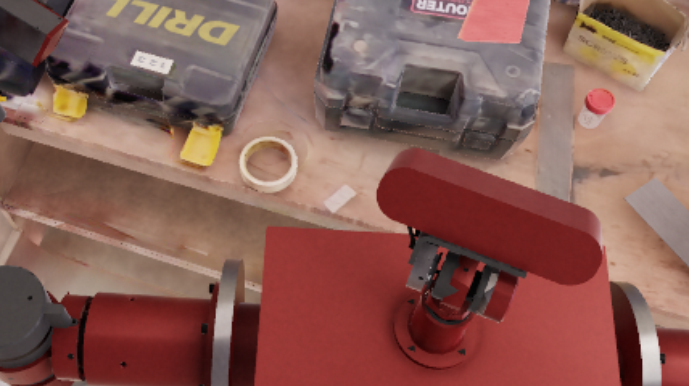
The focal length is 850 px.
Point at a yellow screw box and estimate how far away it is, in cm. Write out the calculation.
Pixel: (627, 63)
Opposite edges: (578, 8), (670, 54)
Size in the image = sqrt((670 - 578)^2 + (54 - 8)^2) = 103 px
Physical size ≈ 16.1 cm
Distance from the camera = focal length * physical size / size in the image = 850 * 16.1 / 103 = 132.9 cm
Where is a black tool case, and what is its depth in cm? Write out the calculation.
Pixel: (387, 61)
Opposite edges: (328, 22), (542, 58)
Size in the image = sqrt((542 - 328)^2 + (58 - 22)^2) = 217 px
Physical size ≈ 31.9 cm
Distance from the camera = focal length * physical size / size in the image = 850 * 31.9 / 217 = 125.0 cm
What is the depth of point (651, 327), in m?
0.741
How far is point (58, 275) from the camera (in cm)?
221.4
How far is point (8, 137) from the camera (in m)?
1.914
